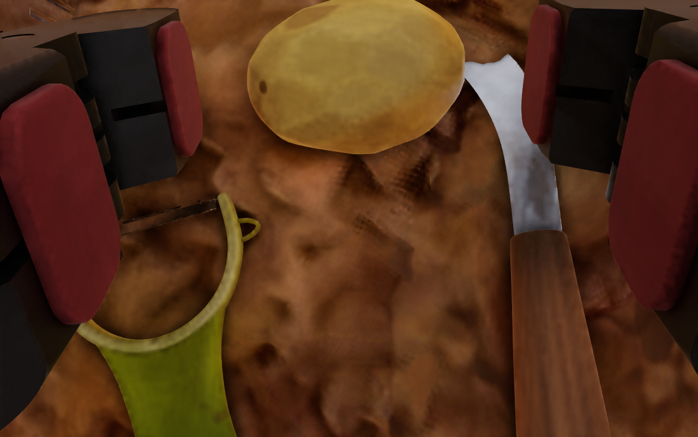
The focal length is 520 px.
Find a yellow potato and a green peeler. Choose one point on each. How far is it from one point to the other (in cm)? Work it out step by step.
Yellow potato: at (313, 68), depth: about 14.6 cm
Green peeler: at (151, 377), depth: about 15.1 cm
Difference across the image: about 10.0 cm
Depth difference = 15.1 - 14.6 = 0.5 cm
Total distance = sqrt(difference across the image^2 + depth difference^2) = sqrt(10.0^2 + 0.5^2) = 10.0 cm
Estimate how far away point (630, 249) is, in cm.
8.4
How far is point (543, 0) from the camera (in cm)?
14.4
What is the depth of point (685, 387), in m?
0.200
